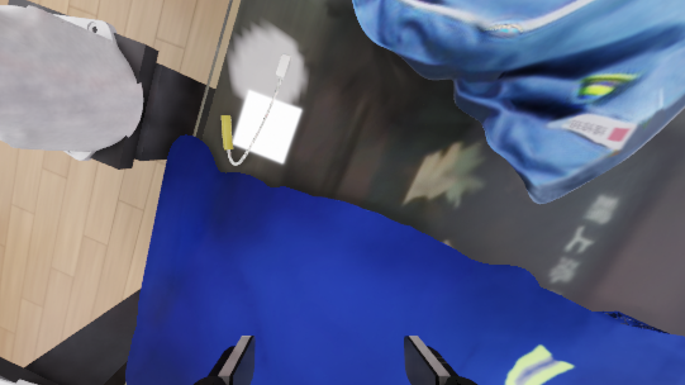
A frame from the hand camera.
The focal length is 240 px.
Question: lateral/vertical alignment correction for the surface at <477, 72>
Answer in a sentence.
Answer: To aim the arm at the surface at <477, 72>, jog it 14.9 cm to the right and 21.4 cm up.

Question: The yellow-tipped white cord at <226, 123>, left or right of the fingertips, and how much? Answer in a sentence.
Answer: Measured left/right from the fingertips, the yellow-tipped white cord sits 12.6 cm to the left.

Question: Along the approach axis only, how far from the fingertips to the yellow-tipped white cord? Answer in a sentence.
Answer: The fingertips would draw even with the yellow-tipped white cord after a forward move of 15.2 cm.

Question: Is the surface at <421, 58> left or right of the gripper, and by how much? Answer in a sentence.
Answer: Lining my fingers up with the surface at <421, 58> takes a sideways move of 10.6 cm to the right.

